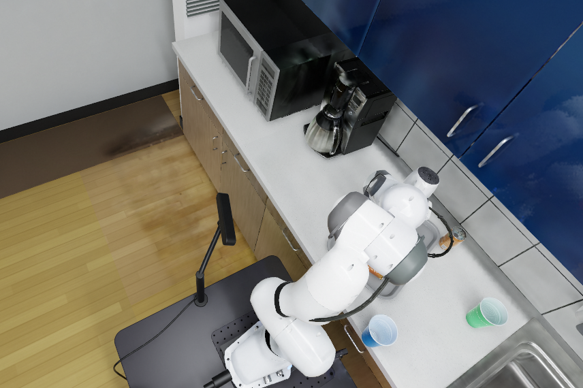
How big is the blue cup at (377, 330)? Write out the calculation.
Real span ≈ 11.8 cm
Edges: (362, 332), (397, 328)
Apparent span = √((397 - 362)² + (332 - 328)²) = 35 px
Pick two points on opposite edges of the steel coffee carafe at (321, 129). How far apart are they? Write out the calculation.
Real span ≈ 14.4 cm
Edges: (309, 125), (341, 136)
Apparent span = √((341 - 309)² + (136 - 125)²) = 34 px
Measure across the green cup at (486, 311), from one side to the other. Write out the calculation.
Real span ≈ 9.1 cm
Edges: (485, 297), (488, 326)
Apparent span = √((488 - 485)² + (326 - 297)²) = 29 px
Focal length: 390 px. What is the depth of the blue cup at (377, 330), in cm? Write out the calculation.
Distance from the camera = focal length · real span / apparent span = 390 · 11.8 / 35 = 131.5 cm
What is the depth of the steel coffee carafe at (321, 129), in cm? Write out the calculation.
Distance from the camera = focal length · real span / apparent span = 390 · 14.4 / 34 = 165.2 cm
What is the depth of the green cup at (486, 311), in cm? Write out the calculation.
Distance from the camera = focal length · real span / apparent span = 390 · 9.1 / 29 = 122.4 cm
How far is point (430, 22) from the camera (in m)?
0.95
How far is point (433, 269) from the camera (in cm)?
146.7
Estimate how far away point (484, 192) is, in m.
1.43
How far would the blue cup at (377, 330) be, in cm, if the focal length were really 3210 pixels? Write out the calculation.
Distance from the camera = focal length · real span / apparent span = 3210 · 11.8 / 35 = 1082.2 cm
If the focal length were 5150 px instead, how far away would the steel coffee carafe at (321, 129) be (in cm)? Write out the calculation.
Distance from the camera = focal length · real span / apparent span = 5150 · 14.4 / 34 = 2181.2 cm
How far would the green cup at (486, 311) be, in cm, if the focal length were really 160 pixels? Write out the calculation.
Distance from the camera = focal length · real span / apparent span = 160 · 9.1 / 29 = 50.2 cm
